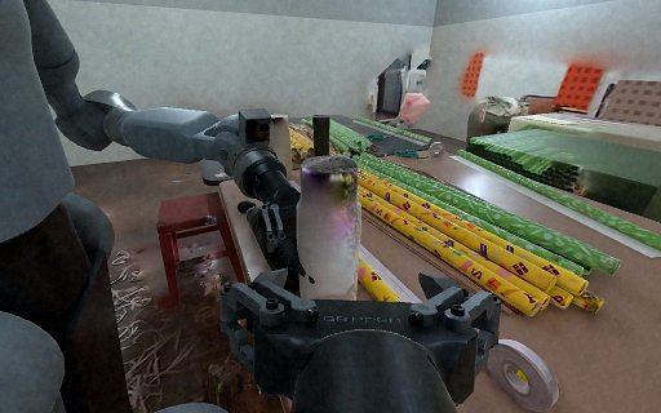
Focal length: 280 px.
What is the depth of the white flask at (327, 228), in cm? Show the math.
Actual size ≈ 6.6 cm
Endpoints: (296, 228), (361, 228)
Apparent size = 361 - 296 = 65 px
Distance = focal length · actual size / apparent size = 280 · 6.6 / 65 = 28.4 cm
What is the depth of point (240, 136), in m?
0.407
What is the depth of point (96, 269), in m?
0.333
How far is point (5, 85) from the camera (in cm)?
20.6
